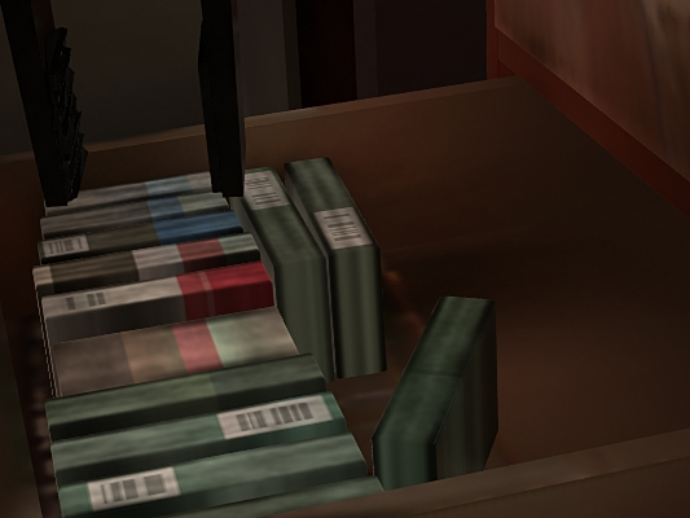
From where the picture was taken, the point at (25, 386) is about 0.64 m away.
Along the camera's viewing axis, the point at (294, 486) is 0.47 m out.
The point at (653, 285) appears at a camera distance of 0.68 m.
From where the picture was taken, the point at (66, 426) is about 0.51 m away.
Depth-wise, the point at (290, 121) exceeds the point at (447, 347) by 0.16 m.
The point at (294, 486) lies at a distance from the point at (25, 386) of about 0.20 m.
